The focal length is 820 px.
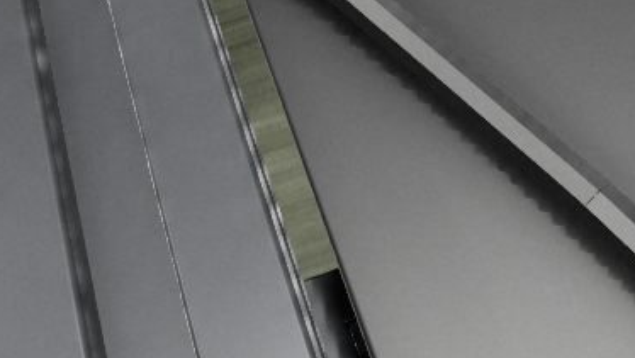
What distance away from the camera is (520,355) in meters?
0.10

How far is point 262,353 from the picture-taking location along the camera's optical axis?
0.08 metres

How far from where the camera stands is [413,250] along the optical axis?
104 millimetres

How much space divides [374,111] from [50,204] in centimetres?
4.7

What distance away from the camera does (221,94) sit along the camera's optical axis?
9.0 centimetres

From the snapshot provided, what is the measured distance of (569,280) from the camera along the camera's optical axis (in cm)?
9.9

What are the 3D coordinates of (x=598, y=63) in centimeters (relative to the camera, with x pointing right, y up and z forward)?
(4.0, 1.7, 11.4)

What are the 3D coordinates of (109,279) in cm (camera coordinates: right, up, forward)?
(-2.1, -1.0, 8.7)

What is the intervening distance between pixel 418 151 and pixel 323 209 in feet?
0.05

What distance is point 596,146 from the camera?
108 mm

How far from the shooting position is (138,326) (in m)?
0.08

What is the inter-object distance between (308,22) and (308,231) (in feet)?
2.66

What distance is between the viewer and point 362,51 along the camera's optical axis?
0.394 feet

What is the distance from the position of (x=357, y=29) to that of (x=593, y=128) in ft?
0.12

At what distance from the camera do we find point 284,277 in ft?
0.26

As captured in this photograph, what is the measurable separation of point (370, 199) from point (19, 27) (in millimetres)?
47

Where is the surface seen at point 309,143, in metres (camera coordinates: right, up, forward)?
(-0.001, 0.005, 0.114)
